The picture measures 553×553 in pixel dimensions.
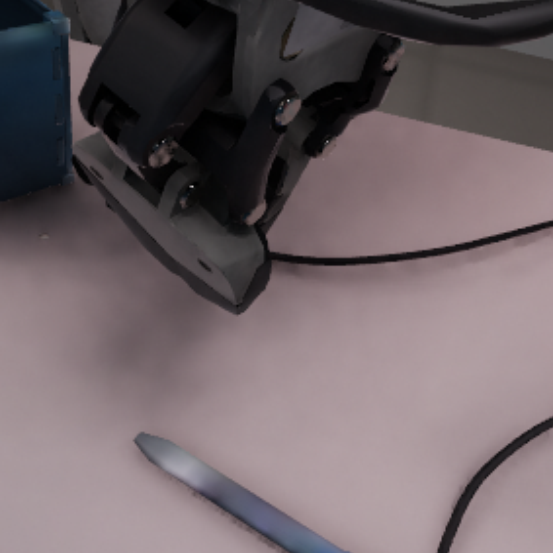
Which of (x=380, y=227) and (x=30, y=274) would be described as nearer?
(x=30, y=274)

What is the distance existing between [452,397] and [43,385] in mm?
164

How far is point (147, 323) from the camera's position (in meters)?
0.339

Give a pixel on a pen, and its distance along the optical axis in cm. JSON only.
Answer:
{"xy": [266, 520], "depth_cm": 26.7}

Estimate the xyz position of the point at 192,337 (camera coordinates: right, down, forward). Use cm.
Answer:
(-3.5, 2.5, 33.7)

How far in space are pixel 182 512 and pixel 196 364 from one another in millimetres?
67

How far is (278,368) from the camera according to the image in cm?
33.0

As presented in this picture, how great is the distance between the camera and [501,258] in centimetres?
40.6

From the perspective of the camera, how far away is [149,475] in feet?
0.933

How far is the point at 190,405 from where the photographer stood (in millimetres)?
310

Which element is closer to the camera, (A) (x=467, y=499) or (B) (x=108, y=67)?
(B) (x=108, y=67)

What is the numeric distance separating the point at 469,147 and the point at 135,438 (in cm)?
30.0

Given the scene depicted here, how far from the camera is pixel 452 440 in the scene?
0.313 meters

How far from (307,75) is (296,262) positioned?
0.657ft

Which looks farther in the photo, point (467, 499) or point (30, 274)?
point (30, 274)

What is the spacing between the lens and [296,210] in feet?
1.360

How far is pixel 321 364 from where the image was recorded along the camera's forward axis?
334 mm

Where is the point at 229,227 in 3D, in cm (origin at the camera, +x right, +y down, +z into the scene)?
(-1.1, -1.2, 19.4)
